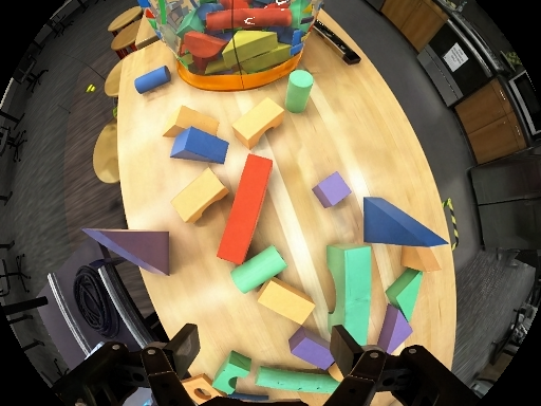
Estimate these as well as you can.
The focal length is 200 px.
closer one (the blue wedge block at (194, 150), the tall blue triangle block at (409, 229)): tall blue triangle block
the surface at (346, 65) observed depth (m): 0.341
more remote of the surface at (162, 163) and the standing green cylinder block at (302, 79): surface at (162, 163)
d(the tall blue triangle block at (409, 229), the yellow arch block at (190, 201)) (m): 0.279
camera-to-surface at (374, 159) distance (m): 0.314
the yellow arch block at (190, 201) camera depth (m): 0.260
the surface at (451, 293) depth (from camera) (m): 0.283
